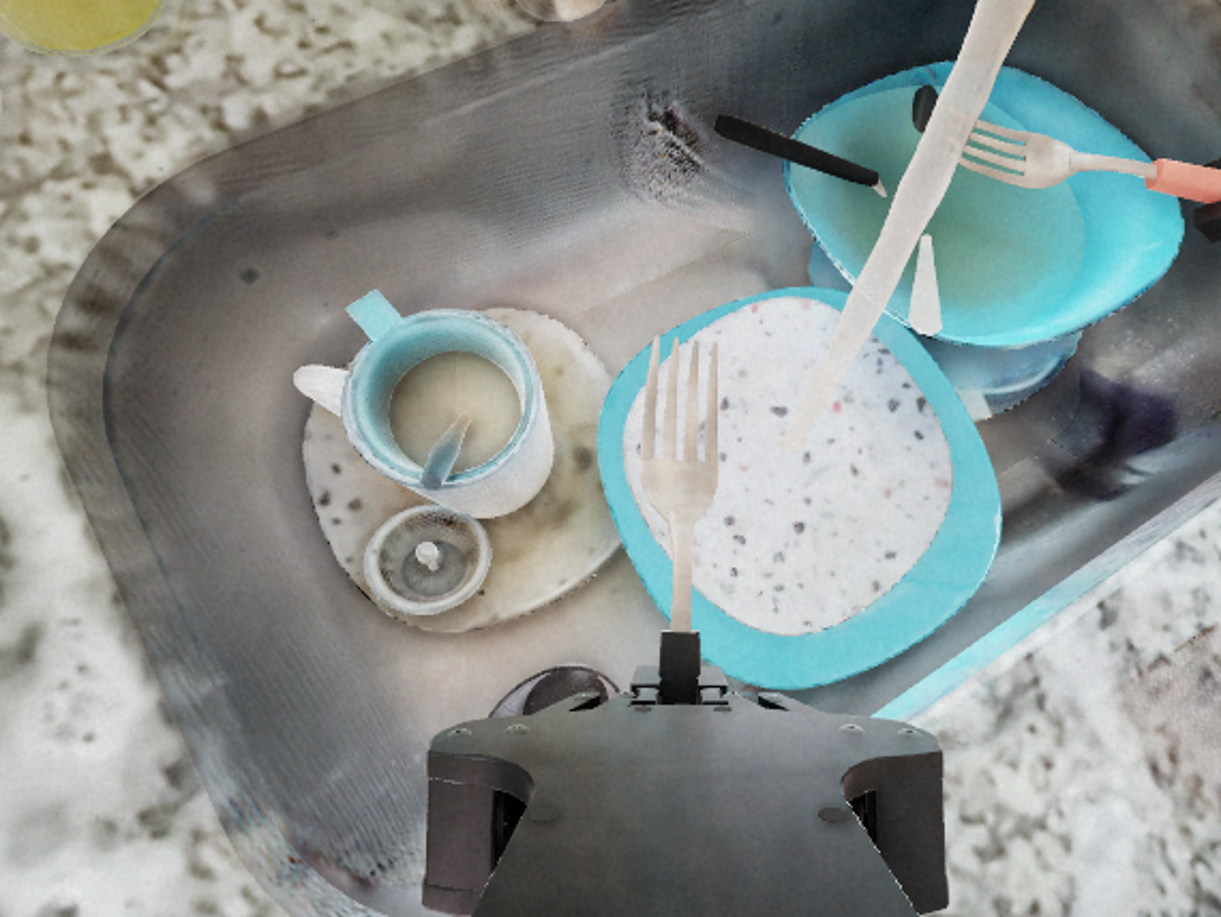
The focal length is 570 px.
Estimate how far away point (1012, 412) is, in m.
0.39
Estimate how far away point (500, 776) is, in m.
0.09
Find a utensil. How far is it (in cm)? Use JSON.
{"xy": [924, 290], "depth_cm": 31.7}
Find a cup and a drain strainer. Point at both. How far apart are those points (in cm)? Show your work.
Cup: pixel (416, 361), depth ≈ 27.5 cm
Drain strainer: pixel (444, 555), depth ≈ 32.3 cm
Difference across the image ≈ 10.1 cm
Depth difference = 32.3 − 27.5 = 4.8 cm
Distance = √(difference across the image² + depth difference²) = √(10.1² + 4.8²) = 11.2 cm
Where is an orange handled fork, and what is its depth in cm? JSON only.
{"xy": [1042, 155], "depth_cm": 22.5}
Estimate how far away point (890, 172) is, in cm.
36.3
